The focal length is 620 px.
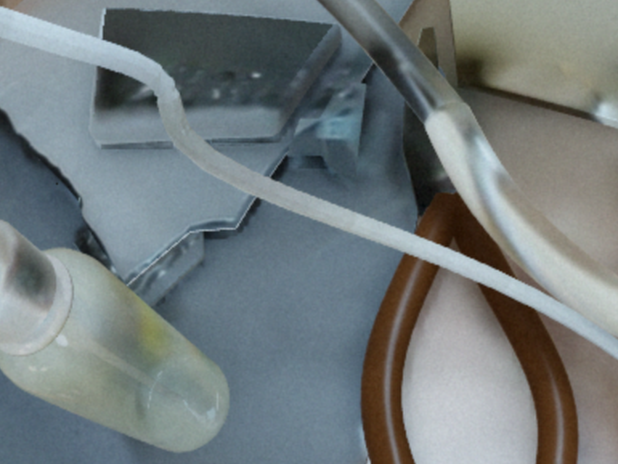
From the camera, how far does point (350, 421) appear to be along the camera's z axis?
0.179 m

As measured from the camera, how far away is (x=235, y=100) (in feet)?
0.725

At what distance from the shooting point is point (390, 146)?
224 mm

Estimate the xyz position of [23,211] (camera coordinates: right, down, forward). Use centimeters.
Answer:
(-12.4, -1.0, 24.7)

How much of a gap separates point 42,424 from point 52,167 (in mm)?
98

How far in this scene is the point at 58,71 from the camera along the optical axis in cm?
26.3

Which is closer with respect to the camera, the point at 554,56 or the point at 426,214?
the point at 426,214

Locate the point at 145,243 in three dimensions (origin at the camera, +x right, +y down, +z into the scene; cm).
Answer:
(-5.9, 0.4, 21.6)

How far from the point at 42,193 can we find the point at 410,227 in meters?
0.156

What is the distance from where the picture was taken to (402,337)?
17.8 cm

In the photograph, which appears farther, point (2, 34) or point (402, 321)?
point (402, 321)

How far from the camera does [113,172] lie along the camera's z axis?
0.748 ft

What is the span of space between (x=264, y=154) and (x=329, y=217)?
12.1cm

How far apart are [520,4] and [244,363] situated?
18.8 cm

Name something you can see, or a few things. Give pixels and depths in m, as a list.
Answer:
- spray bottle [93,339]: 0.117 m
- white cable [8,24]: 0.069 m
- brown handled pliers [402,299]: 0.182 m

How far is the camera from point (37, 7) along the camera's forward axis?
0.315m

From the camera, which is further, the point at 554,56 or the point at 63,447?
the point at 554,56

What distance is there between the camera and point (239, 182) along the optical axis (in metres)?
0.101
